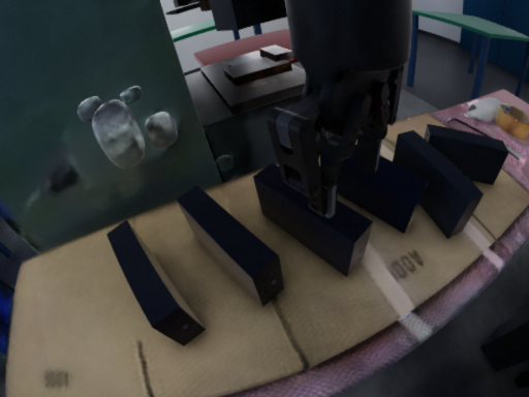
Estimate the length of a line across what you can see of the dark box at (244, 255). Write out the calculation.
Actual size ≈ 16.9 cm
Edge pixels: (183, 194), (280, 291)
Size in the image = sqrt((280 - 183)^2 + (291 - 194)^2) = 137 px
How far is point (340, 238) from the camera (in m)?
0.254
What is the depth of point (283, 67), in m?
0.617
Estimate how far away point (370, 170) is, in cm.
23.2
